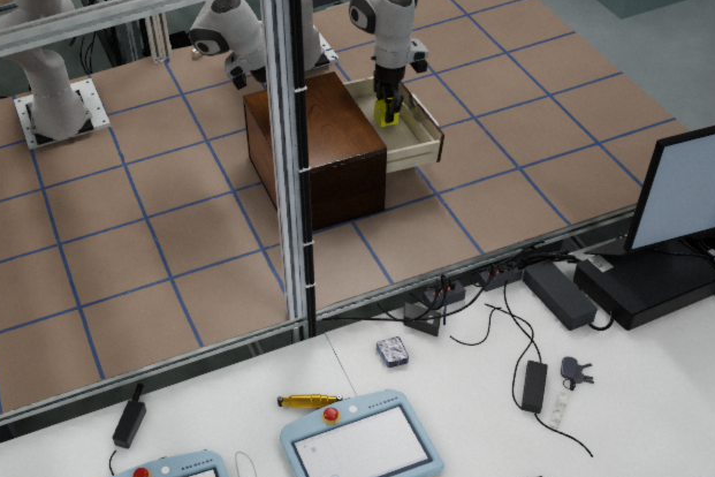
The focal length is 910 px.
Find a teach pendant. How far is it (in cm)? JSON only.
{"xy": [333, 463], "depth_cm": 193.5}
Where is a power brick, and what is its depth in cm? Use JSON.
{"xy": [129, 422], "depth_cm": 204.9}
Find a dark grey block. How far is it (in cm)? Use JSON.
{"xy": [573, 302], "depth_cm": 213.7}
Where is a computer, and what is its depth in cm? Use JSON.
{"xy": [647, 277], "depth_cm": 214.7}
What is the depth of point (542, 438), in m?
1.96
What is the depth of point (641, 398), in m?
2.00
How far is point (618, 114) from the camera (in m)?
2.52
